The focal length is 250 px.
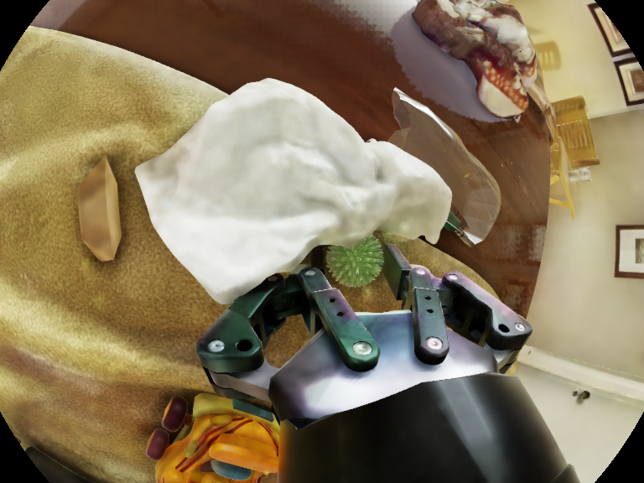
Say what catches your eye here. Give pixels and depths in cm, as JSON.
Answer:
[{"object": "white tissue", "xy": [254, 163], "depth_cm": 12.6}]

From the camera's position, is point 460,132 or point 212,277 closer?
point 212,277

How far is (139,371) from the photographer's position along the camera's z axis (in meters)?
0.118

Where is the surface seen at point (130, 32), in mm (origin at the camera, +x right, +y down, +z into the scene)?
(-161, -175, 112)

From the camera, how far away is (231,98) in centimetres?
12.3

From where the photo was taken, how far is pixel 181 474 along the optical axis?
9.2cm

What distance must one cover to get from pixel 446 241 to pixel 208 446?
26.7 cm

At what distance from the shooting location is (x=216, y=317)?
0.486 ft

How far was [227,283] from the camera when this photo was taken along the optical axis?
0.100m

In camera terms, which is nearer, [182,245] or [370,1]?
[182,245]

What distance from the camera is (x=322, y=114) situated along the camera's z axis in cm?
12.9

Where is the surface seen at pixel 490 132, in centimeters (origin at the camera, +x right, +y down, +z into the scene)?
(23.7, -15.4, 27.3)

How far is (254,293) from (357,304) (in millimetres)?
102

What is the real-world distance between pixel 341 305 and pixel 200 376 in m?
0.112

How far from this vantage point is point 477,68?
231mm

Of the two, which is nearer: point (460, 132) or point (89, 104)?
point (89, 104)

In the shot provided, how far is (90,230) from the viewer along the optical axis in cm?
10.1

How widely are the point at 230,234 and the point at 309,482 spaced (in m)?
0.102
